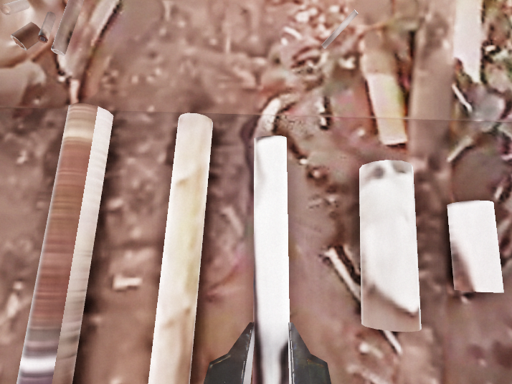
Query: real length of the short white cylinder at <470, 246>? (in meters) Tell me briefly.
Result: It comes to about 0.043 m.
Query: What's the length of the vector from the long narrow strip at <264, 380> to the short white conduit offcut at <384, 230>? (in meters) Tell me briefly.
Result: Roughly 0.083 m in a straight line.
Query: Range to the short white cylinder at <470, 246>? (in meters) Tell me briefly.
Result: Somewhere near 0.156 m.
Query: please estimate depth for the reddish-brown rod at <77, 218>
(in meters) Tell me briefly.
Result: Somewhere near 0.159 m.
